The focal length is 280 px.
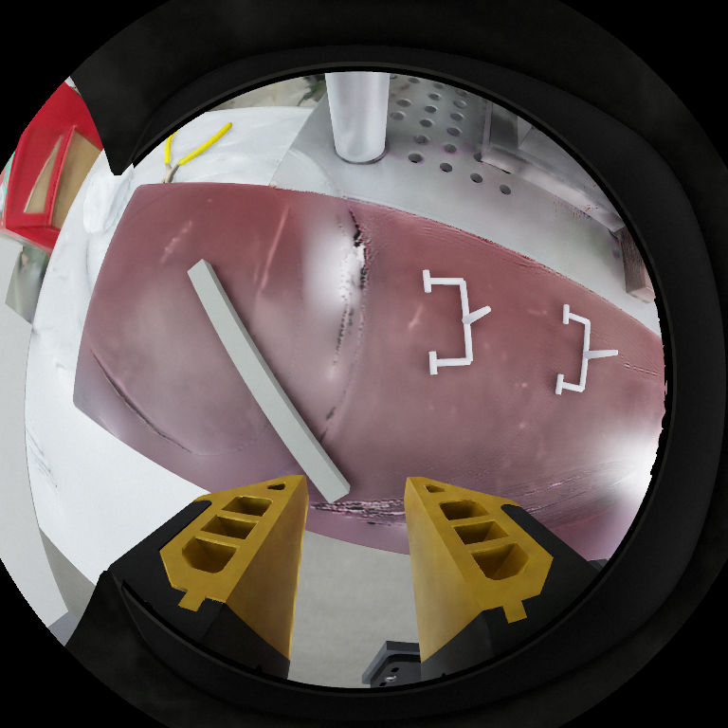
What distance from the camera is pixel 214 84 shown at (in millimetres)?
9

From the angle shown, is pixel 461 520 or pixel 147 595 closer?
pixel 147 595

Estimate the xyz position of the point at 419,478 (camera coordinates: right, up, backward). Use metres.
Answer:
(0.018, -0.037, -0.086)

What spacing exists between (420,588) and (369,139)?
239 mm

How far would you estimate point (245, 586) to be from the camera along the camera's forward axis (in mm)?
38

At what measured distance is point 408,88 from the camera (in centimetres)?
18.1

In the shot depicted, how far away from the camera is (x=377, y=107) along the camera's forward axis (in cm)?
12.6

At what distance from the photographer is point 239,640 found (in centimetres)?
2.9

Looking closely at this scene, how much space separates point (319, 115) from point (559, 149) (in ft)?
0.66

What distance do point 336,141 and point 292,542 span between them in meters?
0.23

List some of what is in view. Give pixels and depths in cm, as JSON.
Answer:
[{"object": "white rag", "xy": [109, 201], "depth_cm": 23.0}, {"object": "yellow handled cutters", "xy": [169, 171], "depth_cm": 24.4}, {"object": "grey bar", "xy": [300, 445], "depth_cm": 16.0}]

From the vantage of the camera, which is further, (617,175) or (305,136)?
(305,136)

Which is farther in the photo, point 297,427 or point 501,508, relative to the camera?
point 297,427

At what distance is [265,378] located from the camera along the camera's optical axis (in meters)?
0.16

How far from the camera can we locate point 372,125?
0.462ft

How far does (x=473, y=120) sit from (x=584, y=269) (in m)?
0.17

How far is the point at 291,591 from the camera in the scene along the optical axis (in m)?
0.06

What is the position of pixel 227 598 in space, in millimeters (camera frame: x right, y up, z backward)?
(-22, -37, -31)
